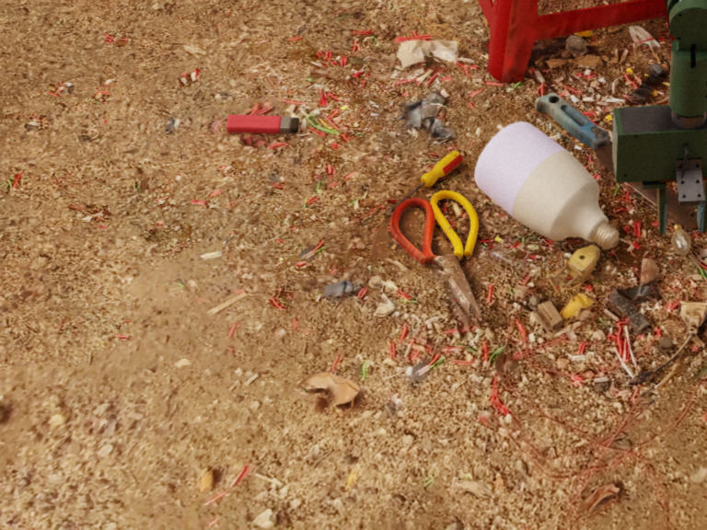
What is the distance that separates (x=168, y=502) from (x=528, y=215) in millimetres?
519

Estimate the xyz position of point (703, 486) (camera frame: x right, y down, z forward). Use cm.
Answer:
(35.6, 22.5, 256.9)

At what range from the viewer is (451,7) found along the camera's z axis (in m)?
3.106

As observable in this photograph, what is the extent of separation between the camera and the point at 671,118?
8.724 feet

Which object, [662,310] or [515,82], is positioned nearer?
[662,310]

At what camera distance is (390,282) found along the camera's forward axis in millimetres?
2781

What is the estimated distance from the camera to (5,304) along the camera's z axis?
2787 mm

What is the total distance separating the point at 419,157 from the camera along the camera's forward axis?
292.0 cm

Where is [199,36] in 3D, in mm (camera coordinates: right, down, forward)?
(-189, -280, 3090)

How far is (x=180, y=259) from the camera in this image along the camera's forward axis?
282.3 cm

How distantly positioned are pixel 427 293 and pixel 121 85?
510mm

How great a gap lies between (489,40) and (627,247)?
1.259 feet

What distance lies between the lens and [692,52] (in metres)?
2.590

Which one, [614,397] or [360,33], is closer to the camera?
[614,397]

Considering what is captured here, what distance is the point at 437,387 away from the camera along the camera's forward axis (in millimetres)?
2673

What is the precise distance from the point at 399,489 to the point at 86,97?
2.326 ft

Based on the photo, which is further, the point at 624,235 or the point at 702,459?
the point at 624,235
